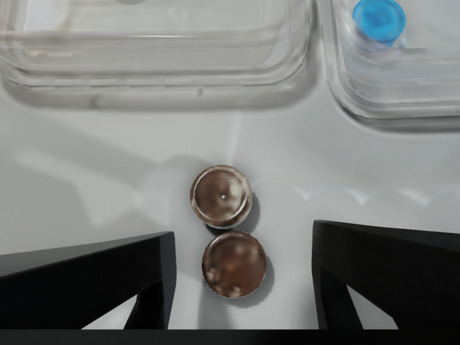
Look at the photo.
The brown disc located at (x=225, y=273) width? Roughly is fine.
2cm.

